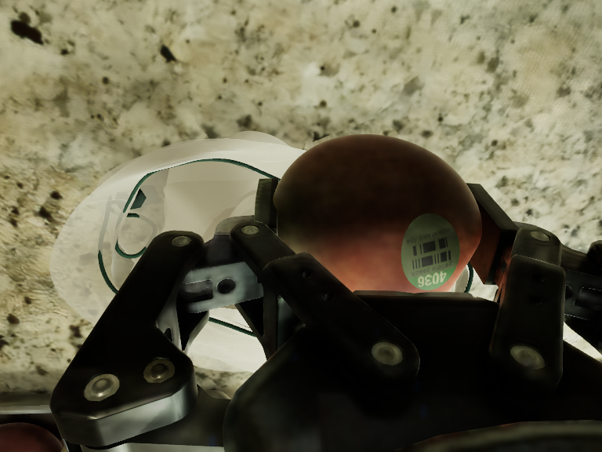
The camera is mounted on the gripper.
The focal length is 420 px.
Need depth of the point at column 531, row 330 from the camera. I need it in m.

0.082 m or so.

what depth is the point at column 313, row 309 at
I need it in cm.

I'd estimate 8.5 cm.

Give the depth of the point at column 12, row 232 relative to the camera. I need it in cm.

I'd say 30.1 cm.

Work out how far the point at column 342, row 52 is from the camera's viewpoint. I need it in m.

The point at column 342, row 52 sits about 0.247 m away.

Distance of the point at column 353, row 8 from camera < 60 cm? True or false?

True.

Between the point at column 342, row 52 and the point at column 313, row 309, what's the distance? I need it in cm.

Approximately 20.2 cm.

